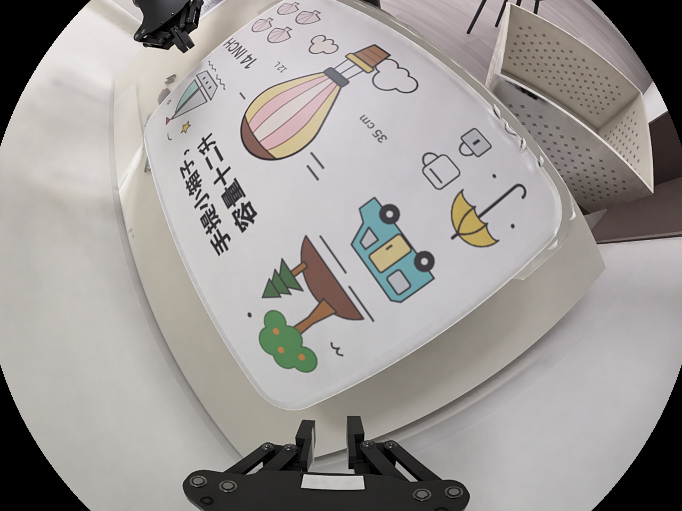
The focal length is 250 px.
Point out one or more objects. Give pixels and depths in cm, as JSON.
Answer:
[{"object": "hard suitcase", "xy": [283, 191], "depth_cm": 15.1}]

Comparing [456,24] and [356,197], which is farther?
[456,24]

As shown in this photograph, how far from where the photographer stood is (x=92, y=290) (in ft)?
0.767

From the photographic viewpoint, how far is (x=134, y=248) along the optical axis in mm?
344

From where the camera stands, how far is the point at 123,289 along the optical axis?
0.293m

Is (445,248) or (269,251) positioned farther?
(269,251)

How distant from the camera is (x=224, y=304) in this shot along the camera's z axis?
0.160 m

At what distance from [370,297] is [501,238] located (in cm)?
8.4

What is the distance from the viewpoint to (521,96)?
0.264 meters

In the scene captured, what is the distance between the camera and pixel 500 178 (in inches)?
4.78

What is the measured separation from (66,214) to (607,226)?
1.714 m

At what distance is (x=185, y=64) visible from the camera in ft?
1.116

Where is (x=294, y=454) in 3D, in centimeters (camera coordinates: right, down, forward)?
(-2.0, 8.5, 8.0)

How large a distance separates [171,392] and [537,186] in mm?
479

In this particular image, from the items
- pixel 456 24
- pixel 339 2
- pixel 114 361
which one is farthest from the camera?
pixel 456 24

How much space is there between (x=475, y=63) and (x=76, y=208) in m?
1.632

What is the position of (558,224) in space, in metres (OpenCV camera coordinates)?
(0.138, -0.020, 0.113)

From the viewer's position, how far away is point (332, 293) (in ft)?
0.469
